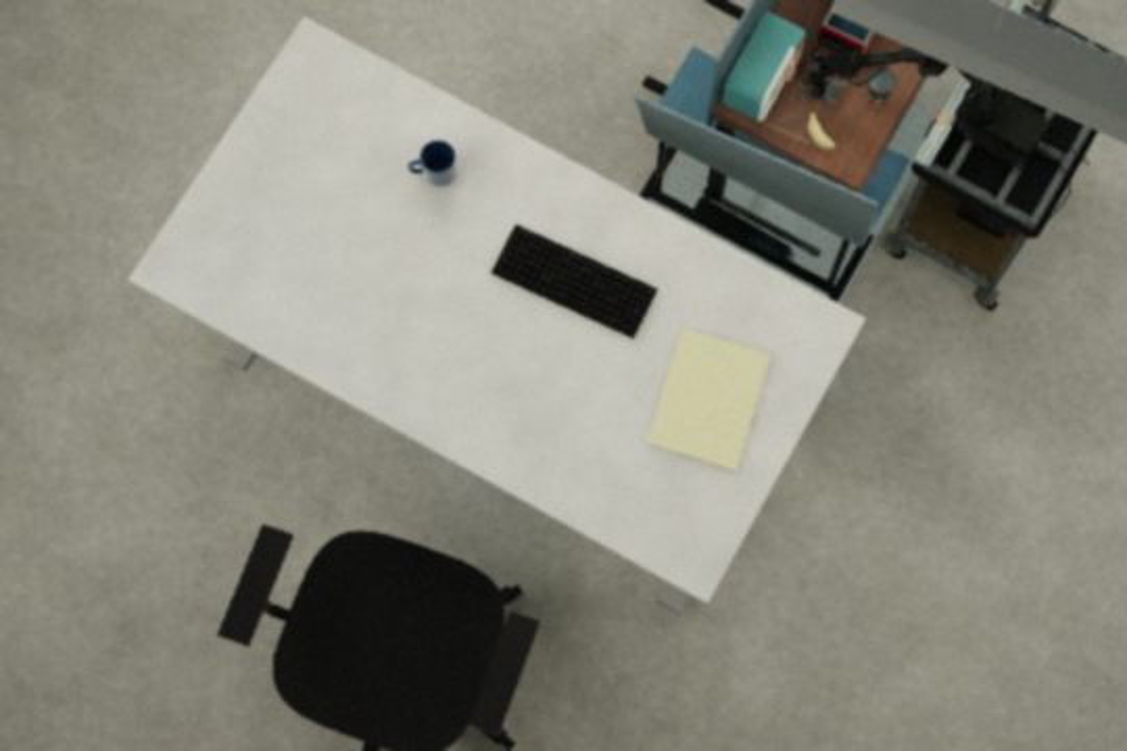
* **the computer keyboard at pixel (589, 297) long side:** 0.36 meters.
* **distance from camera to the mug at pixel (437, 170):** 4.46 meters.
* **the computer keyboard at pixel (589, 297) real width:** 0.13 meters.
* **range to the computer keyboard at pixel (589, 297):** 4.38 meters.
